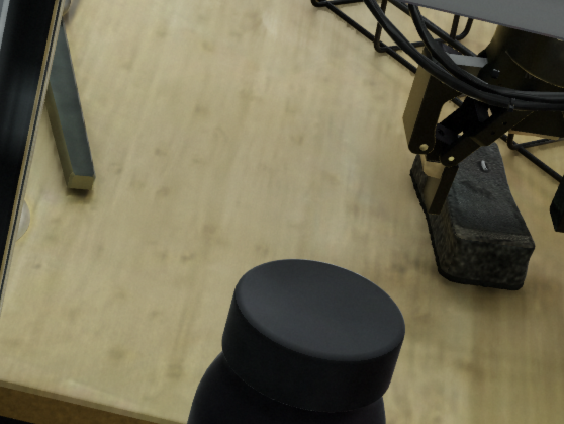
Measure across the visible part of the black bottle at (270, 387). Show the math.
Actual size ≈ 7.4 cm
Edge pixels: (205, 371), (385, 416)
Apparent size = √((385 - 205)² + (416 - 371)²) = 186 px
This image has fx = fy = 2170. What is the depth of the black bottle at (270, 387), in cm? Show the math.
Depth = focal length · actual size / apparent size = 2170 · 7.4 / 186 = 86.3 cm
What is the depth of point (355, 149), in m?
1.35
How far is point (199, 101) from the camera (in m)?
1.35
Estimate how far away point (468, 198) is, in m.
1.27
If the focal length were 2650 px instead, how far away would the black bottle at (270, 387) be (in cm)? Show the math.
Depth = focal length · actual size / apparent size = 2650 · 7.4 / 186 = 105.4 cm
